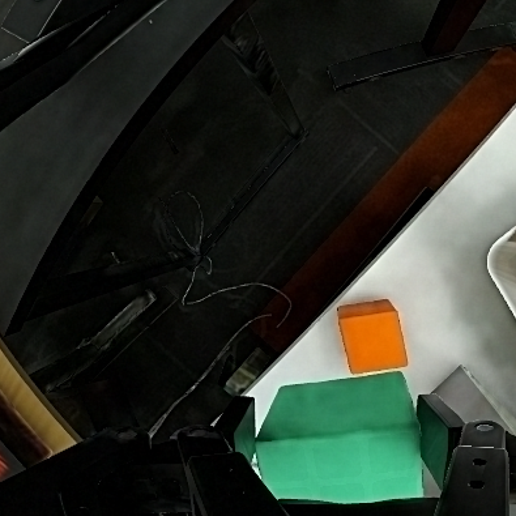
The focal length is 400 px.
Q: Looking at the picture, what's the actual width of the orange toy block at x=370, y=345 (metres)?
A: ~0.053 meters
Q: How far does the camera sit from the orange toy block at x=370, y=345 (metres)?
A: ~0.356 meters
